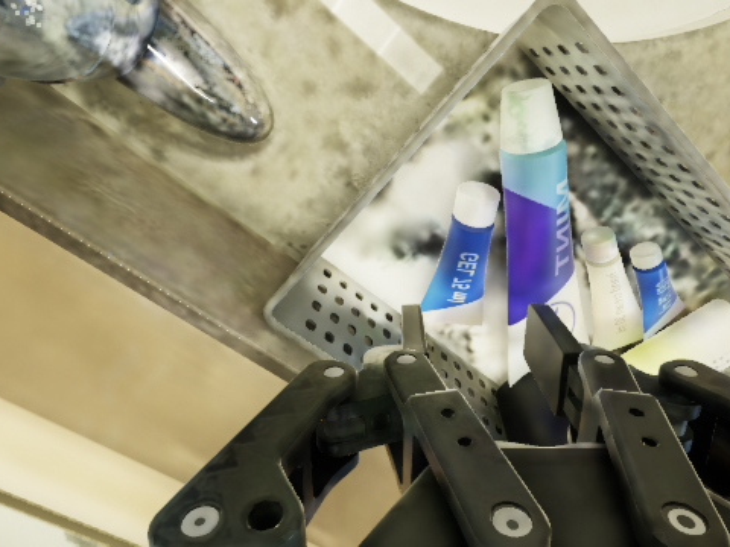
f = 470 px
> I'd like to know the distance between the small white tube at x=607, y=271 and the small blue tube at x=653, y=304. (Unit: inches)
About 1.5 inches
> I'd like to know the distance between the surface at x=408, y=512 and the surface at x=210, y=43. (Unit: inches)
About 7.1 inches
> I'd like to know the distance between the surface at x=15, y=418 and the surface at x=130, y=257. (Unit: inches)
About 2.6 inches
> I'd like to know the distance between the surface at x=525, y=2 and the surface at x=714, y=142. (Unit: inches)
About 5.1 inches
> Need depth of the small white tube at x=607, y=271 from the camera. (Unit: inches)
About 8.6 inches
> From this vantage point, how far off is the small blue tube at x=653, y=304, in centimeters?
About 23.2 centimeters
